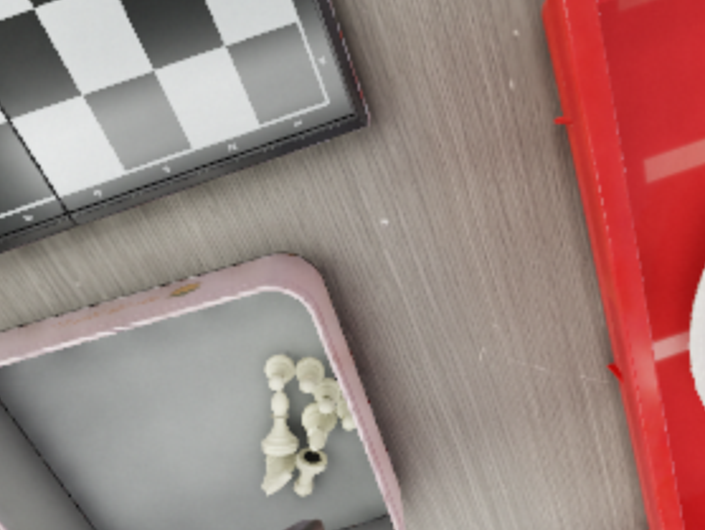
Query: Who is nearer to the camera, the point at column 602, row 138 or the point at column 518, row 249?
Result: The point at column 602, row 138
Query: How much distance lies between the point at column 237, row 110 and the point at column 432, row 209, point to point? Roughly is fine. Don't use digits.
Result: Ten centimetres
Query: What depth does the camera see the point at column 526, row 485 at? Roughly is fine. Don't use digits.
Result: Thirty-five centimetres
